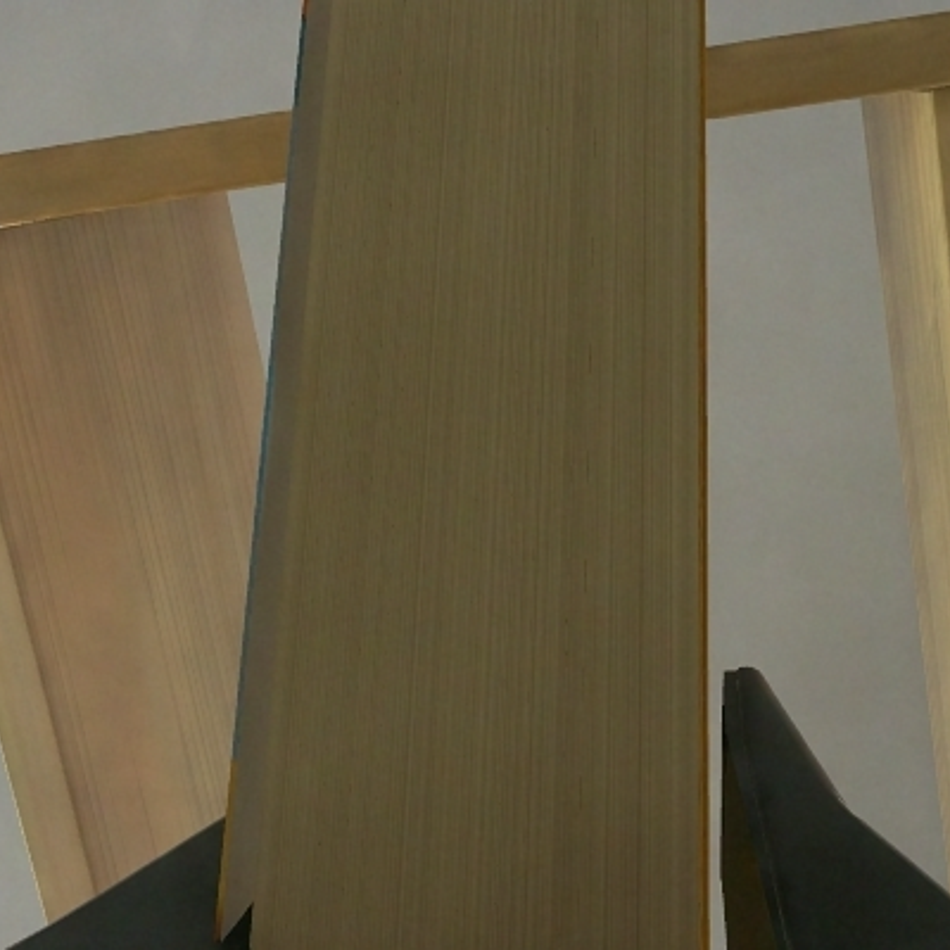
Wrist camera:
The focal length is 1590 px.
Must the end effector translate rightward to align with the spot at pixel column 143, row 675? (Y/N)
N.
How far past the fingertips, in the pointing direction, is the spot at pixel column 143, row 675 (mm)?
141 millimeters.
